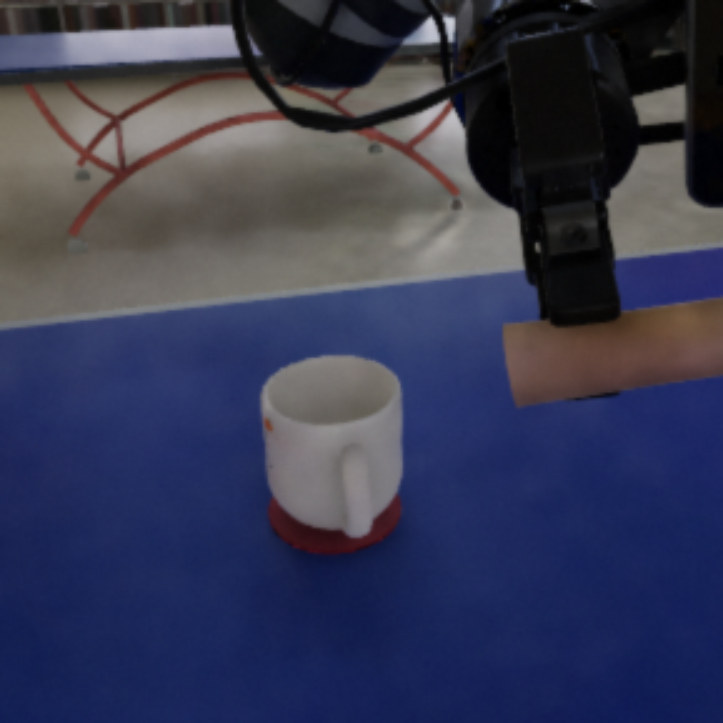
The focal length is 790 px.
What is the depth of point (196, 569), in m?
0.49
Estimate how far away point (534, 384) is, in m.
0.25
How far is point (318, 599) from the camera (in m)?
0.46
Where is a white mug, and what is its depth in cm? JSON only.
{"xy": [328, 429], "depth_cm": 46.3}
